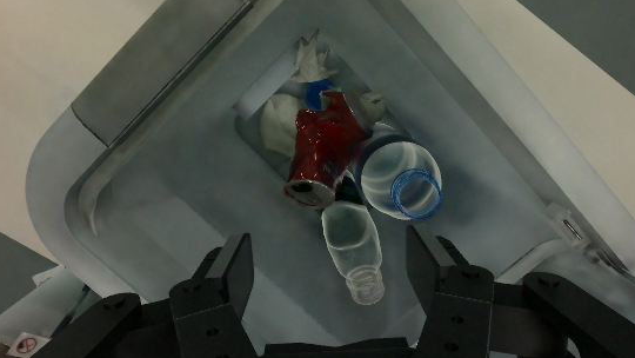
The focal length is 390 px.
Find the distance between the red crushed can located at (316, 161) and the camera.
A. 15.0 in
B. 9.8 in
A.
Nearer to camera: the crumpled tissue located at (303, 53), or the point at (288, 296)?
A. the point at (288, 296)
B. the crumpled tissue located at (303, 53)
A.
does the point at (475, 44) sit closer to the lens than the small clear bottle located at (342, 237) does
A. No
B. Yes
B.
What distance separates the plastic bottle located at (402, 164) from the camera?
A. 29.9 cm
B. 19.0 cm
A.
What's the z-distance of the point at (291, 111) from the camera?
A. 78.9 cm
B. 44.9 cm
B.
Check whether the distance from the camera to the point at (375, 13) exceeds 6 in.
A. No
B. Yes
B.
